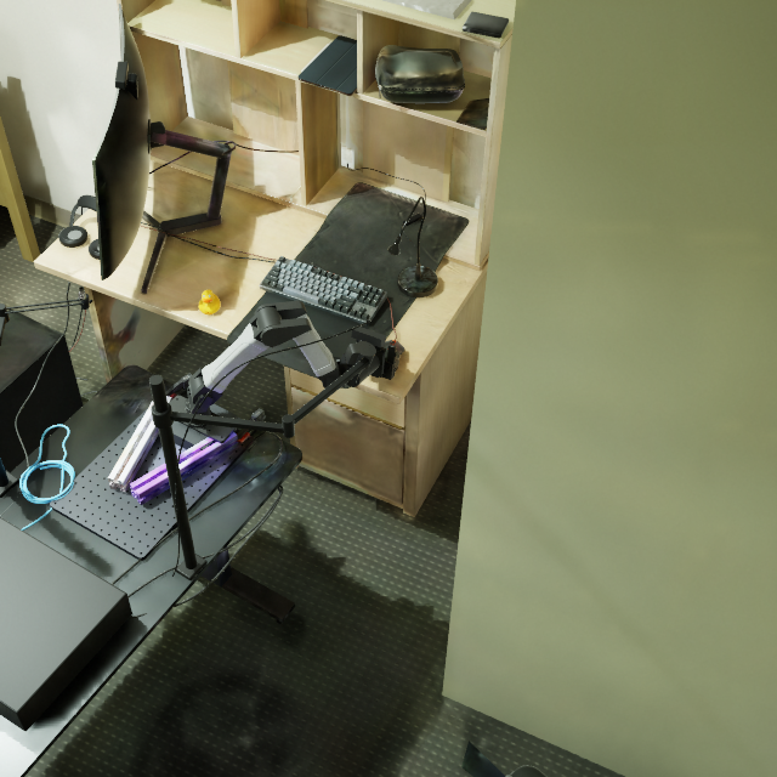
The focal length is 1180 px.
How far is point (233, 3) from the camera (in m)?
3.313
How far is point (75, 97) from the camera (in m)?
4.297
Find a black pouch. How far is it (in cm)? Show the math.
Pixel: (420, 66)
Edge pixels: (375, 74), (463, 74)
Span in pixels = 463 - 375 = 88 px
True span ≈ 24.2 cm
Distance = focal length × true span / span in pixels = 1180 × 24.2 / 88 = 324.5 cm
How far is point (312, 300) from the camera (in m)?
3.421
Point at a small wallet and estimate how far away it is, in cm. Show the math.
Pixel: (489, 29)
Edge pixels: (466, 20), (504, 28)
Span in pixels = √((504 - 466)² + (28 - 20)²) = 39 px
True span ≈ 10.2 cm
Distance = focal length × true span / span in pixels = 1180 × 10.2 / 39 = 308.6 cm
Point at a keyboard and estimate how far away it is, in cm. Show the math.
Pixel: (329, 284)
Edge pixels: (268, 272), (379, 309)
Span in pixels = √((379 - 268)² + (309 - 272)²) = 117 px
True span ≈ 35.8 cm
Distance = focal length × true span / span in pixels = 1180 × 35.8 / 117 = 361.1 cm
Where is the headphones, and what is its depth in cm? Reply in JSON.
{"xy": [67, 234], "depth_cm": 359.6}
